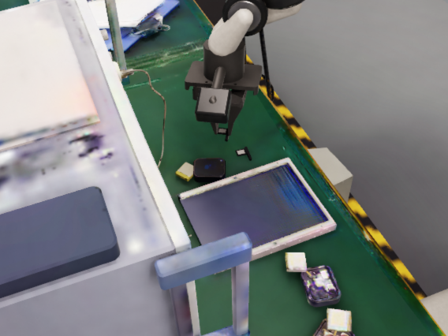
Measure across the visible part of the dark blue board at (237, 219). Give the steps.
Physical size ≈ 18.0 cm
Edges: (194, 234), (314, 193)
Size in the image = √((314 − 194)² + (234 − 193)²) = 127 px
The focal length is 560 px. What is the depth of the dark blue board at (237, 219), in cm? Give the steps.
Distance = focal length × physical size ÷ size in the image = 560 × 18.0 ÷ 127 = 79.4 cm
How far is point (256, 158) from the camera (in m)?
0.867
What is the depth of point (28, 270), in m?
0.408
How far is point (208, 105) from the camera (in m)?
0.713
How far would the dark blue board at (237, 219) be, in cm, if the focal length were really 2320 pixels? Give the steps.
Distance = focal length × physical size ÷ size in the image = 2320 × 18.0 ÷ 127 = 328.8 cm
